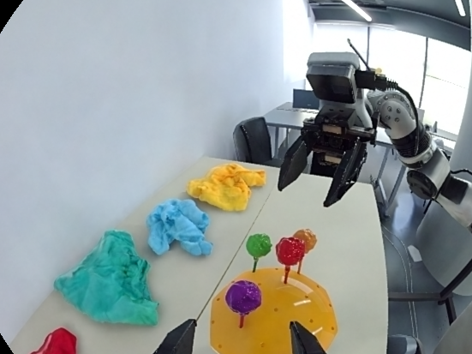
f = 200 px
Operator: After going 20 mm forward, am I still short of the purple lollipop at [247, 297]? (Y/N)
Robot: Y
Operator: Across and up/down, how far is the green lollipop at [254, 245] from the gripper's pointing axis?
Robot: right: 7 mm; down: 12 mm
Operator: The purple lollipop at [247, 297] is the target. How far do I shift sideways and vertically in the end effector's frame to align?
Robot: right: 1 mm; down: 13 mm
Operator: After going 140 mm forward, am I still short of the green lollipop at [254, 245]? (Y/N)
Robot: N
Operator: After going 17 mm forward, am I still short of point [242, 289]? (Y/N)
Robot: Y
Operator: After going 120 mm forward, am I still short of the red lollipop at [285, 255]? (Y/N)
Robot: N
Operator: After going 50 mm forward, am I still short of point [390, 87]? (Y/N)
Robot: Y
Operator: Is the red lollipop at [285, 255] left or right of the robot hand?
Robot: right
